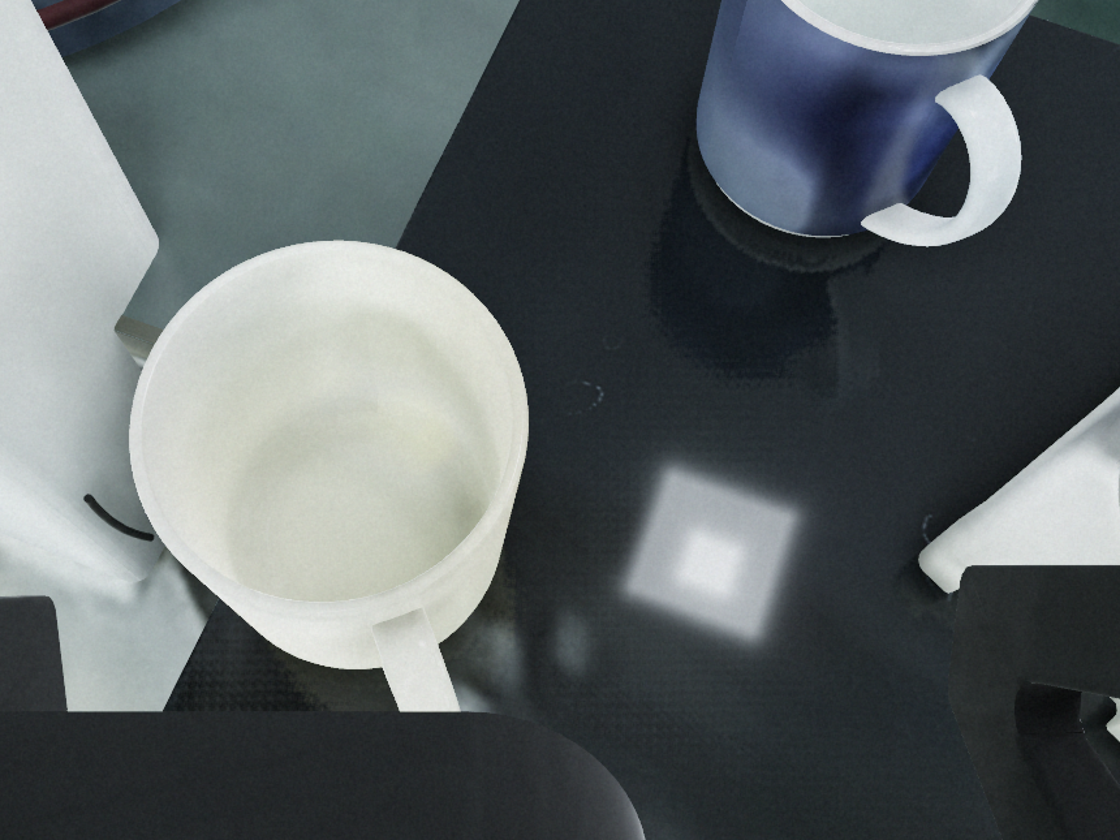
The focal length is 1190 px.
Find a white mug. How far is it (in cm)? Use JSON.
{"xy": [306, 443], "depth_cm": 34.2}
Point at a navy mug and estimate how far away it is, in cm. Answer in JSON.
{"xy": [789, 140], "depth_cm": 32.7}
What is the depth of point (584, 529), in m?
0.345
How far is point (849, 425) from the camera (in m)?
0.357
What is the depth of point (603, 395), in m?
0.359
